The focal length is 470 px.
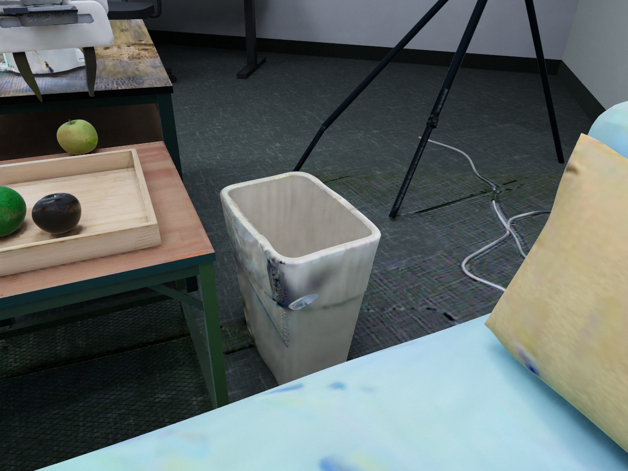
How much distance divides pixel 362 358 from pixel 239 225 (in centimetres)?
46.3

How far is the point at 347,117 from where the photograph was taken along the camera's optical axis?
2.67m

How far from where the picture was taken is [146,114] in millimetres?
1372

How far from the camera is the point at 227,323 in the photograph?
1.22 m

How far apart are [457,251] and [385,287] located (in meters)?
0.33

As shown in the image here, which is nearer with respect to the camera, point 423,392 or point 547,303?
point 547,303

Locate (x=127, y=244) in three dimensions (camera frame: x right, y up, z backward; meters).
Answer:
(-0.253, -0.012, -0.634)

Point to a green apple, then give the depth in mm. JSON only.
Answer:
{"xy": [69, 140], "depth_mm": 874}

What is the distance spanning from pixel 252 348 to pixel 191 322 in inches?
6.60

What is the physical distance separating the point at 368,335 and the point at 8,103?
3.111 feet

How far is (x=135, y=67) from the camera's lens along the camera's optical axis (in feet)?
3.73

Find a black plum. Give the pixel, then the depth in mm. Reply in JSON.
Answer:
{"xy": [58, 206], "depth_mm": 628}

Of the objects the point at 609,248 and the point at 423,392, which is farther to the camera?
the point at 423,392

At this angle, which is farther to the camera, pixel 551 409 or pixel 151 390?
pixel 151 390

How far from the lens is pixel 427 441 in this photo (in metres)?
0.42

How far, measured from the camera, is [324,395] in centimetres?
46.2

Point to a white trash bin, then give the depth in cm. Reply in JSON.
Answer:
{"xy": [328, 264], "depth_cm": 82.7}

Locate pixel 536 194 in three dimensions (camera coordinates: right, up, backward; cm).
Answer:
(89.9, 16.6, -189.4)

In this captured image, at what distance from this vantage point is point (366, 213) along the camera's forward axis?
173.1cm

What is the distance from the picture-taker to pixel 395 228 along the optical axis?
1.64 metres
